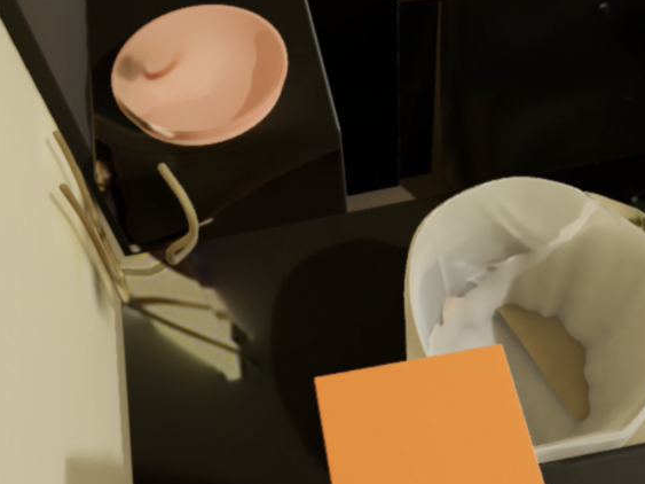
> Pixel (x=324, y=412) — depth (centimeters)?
I'd estimate 37.0 cm.
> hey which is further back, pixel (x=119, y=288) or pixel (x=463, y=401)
pixel (x=119, y=288)
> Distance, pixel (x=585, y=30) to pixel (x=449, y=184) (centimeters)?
About 40.5 cm.
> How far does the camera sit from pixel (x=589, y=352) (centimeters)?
About 68.7 cm from the camera.
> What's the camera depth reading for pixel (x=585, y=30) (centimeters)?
Close to 121.5 cm.
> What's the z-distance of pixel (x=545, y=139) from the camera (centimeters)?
Its depth is about 131.9 cm.
